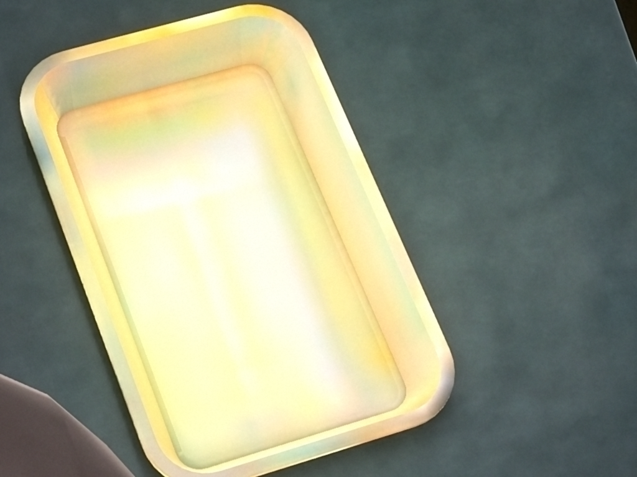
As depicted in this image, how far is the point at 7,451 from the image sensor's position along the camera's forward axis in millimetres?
376

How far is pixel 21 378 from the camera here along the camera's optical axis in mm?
942

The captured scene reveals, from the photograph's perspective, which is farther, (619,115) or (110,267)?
(619,115)

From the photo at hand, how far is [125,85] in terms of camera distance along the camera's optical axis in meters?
0.99

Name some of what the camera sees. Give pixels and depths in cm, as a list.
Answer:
- pale yellow tray [272,233]: 98.0 cm

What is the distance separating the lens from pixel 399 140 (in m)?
1.01

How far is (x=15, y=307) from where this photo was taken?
95.4 centimetres

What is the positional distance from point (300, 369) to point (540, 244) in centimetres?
11.6

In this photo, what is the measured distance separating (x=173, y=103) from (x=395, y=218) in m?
0.10

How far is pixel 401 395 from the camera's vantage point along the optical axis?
956 millimetres

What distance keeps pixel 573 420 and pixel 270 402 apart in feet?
0.39

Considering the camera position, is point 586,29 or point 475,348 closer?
point 475,348

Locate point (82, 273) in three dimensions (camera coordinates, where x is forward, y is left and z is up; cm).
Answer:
(93.4, 9.0, -1.3)

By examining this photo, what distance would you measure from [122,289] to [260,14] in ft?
0.42

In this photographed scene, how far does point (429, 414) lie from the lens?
929 mm

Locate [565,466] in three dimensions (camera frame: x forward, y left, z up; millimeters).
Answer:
(956, -96, -89)

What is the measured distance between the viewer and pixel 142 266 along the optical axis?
966mm
